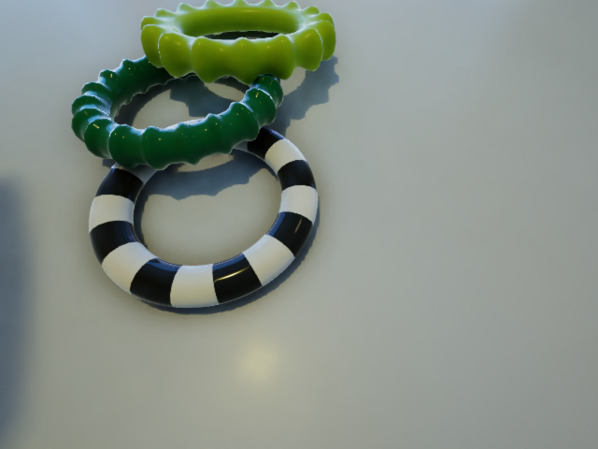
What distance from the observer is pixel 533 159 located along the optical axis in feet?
0.329

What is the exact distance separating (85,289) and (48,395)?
0.023m

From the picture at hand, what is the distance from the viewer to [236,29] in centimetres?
13.5

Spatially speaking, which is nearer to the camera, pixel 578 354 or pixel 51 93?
pixel 578 354

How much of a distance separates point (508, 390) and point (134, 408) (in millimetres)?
82

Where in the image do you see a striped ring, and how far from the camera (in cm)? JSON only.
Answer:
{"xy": [296, 196], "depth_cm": 8.5}

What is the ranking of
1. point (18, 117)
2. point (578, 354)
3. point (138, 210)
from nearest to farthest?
1. point (578, 354)
2. point (138, 210)
3. point (18, 117)

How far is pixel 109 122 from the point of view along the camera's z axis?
8.9 centimetres

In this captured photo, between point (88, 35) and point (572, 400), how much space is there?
8.04 inches

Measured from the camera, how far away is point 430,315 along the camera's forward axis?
7.7 centimetres

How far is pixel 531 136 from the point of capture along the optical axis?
10.6cm

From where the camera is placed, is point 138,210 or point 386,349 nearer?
point 386,349

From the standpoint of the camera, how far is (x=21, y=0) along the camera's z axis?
0.155 metres

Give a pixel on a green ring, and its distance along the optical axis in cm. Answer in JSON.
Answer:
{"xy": [134, 142], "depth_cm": 8.4}

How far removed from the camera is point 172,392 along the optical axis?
0.071m

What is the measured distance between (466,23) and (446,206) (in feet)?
0.341

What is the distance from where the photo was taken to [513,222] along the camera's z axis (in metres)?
0.089

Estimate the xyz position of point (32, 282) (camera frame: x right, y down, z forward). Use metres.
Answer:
(-0.067, 0.015, 0.085)

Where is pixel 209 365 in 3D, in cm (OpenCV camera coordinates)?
(-2.0, 3.2, 7.4)
